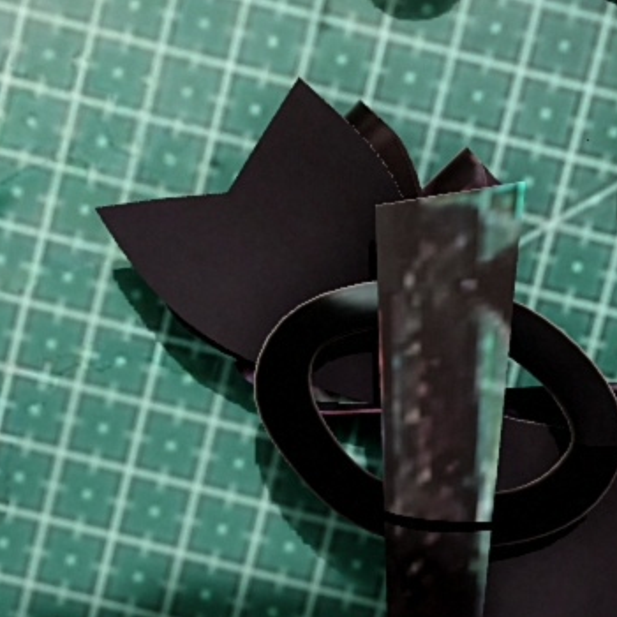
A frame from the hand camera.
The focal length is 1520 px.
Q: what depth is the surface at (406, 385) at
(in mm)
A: 187 mm from the camera.
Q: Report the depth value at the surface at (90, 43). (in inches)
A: Roughly 8.6 in from the viewpoint.
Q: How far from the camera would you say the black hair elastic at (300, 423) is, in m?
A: Close to 0.190 m.
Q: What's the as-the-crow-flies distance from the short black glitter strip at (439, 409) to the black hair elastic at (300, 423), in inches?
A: roughly 0.7 in
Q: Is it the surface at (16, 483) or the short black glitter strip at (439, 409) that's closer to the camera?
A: The short black glitter strip at (439, 409) is nearer the lens.
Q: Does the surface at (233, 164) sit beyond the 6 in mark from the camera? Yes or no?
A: yes
